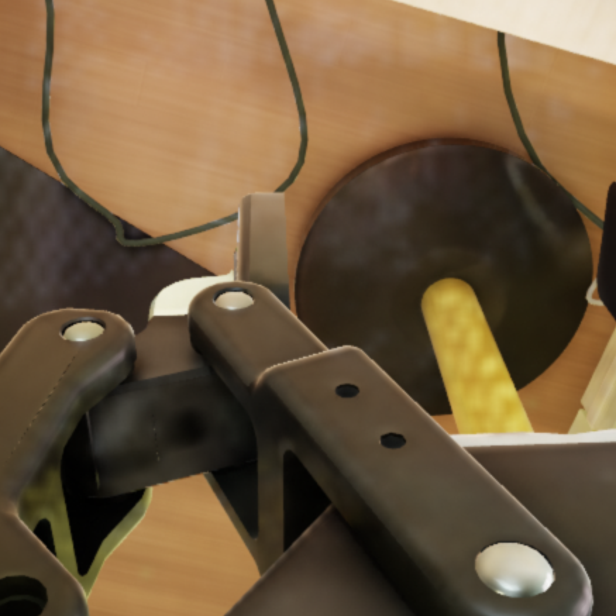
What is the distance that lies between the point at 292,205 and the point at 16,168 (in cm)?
31.7

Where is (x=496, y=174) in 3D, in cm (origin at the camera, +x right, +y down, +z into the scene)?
(20.8, -14.8, 107.2)

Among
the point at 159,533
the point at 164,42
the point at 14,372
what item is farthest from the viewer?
the point at 159,533

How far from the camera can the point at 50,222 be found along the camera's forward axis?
1115mm

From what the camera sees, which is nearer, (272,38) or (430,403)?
(272,38)

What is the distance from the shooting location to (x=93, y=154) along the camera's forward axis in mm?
1086

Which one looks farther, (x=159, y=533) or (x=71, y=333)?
(x=159, y=533)

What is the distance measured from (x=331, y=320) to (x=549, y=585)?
1.062m

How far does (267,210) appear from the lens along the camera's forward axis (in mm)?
151

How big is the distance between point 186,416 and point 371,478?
0.041 metres

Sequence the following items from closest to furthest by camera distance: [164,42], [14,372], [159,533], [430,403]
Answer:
[14,372], [164,42], [430,403], [159,533]

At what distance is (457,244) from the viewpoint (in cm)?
107.9

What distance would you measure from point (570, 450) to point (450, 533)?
2.6 centimetres

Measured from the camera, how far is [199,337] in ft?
0.382

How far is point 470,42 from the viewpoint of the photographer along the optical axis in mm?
1052

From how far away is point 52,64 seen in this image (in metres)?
1.040

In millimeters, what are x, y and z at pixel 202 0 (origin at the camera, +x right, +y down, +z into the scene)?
(-112, -325, 1020)

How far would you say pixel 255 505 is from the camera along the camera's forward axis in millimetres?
120

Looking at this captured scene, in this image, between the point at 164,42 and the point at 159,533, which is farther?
the point at 159,533

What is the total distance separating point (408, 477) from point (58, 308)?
1.123 meters

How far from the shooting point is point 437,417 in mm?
1256

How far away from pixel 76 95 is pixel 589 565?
1.044 meters

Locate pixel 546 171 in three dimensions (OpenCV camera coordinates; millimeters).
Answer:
(270, -155, 1105)
